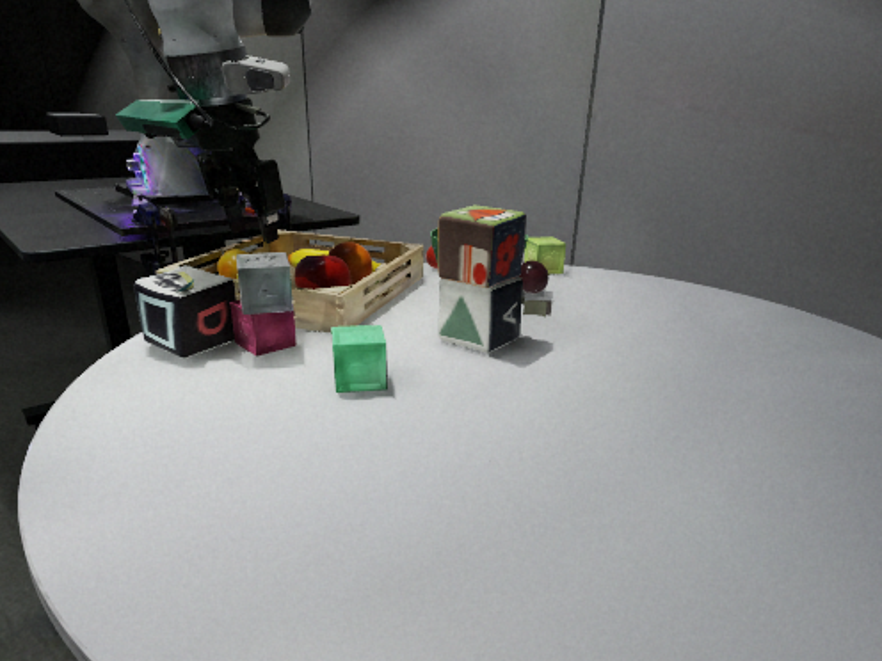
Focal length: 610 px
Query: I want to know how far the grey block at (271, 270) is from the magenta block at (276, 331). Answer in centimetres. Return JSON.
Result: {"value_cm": 7.9}
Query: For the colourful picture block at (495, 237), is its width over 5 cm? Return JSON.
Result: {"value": true}
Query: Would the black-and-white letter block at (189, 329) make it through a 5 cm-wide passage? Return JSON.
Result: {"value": false}
